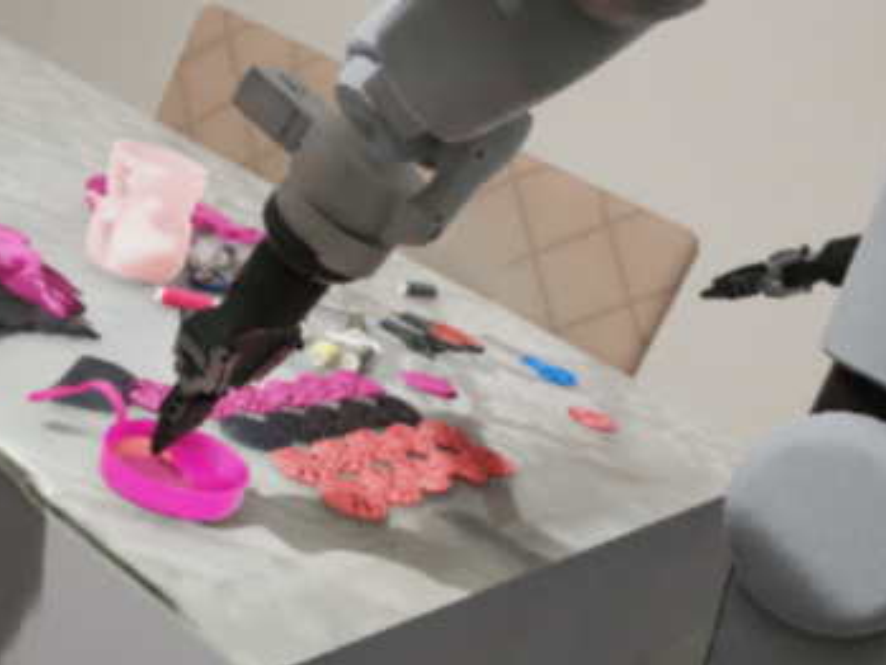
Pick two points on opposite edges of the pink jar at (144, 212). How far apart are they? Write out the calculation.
Physical size ≈ 8.6 cm
Endpoints: (99, 200), (190, 225)
Size in the image = √((190 - 99)² + (225 - 200)²) = 94 px
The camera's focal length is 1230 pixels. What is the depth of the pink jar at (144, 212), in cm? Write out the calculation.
Depth = focal length × physical size / size in the image = 1230 × 8.6 / 94 = 112.5 cm
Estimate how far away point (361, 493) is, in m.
0.892
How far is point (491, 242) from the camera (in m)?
1.637
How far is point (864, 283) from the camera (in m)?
0.804
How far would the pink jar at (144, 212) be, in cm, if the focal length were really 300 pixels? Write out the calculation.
Depth = focal length × physical size / size in the image = 300 × 8.6 / 94 = 27.4 cm
